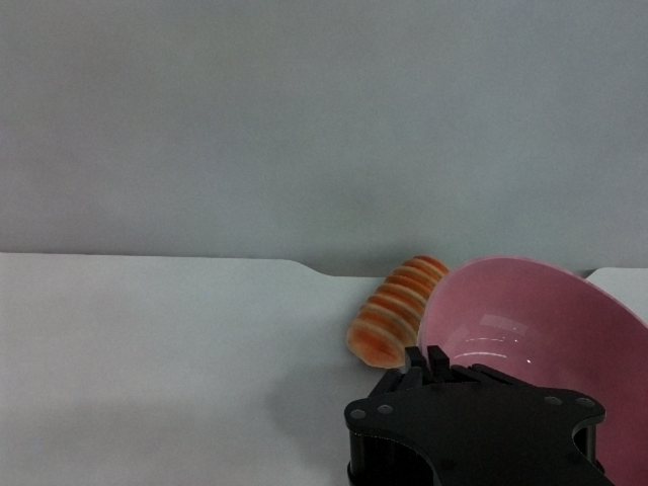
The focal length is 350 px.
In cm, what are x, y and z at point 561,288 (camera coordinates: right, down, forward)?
(15.8, 3.0, 23.3)

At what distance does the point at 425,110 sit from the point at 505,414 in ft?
0.802

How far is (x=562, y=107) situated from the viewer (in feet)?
0.982

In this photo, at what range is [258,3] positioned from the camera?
234 mm

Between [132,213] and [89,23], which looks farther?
[132,213]

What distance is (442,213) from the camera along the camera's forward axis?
37.5cm

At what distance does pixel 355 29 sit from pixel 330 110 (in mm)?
61

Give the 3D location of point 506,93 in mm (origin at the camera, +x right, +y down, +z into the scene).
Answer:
(150, -123, 288)

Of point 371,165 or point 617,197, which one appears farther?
point 617,197

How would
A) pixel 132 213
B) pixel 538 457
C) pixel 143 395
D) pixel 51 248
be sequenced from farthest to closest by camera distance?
pixel 51 248 > pixel 132 213 > pixel 143 395 > pixel 538 457

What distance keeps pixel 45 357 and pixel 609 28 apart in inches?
20.44

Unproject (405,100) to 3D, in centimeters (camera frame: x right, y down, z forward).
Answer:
(6.7, -11.7, 28.6)

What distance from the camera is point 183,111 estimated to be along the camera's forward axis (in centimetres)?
28.1

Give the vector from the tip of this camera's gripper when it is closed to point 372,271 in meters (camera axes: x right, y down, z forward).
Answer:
(0.007, -0.029, 0.244)

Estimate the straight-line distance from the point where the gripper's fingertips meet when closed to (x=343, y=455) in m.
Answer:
0.132

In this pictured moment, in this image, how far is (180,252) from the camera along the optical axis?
1.282 ft

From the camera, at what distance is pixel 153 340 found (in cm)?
32.1

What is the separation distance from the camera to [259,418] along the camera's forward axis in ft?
0.928

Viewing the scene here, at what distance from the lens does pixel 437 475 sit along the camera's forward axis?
9.4 cm

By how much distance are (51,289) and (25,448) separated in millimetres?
151

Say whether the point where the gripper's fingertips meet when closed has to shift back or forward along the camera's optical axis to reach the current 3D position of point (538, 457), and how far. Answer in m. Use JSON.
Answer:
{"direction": "back", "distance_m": 0.094}

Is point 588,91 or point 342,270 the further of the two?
point 342,270

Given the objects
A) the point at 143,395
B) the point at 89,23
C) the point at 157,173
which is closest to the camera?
the point at 89,23

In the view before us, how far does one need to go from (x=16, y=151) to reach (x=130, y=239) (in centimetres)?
11.9

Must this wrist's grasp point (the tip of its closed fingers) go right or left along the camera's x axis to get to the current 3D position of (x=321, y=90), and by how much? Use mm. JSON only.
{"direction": "left", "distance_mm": 55}

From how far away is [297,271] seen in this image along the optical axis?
1.304 feet

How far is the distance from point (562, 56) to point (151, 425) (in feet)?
1.403
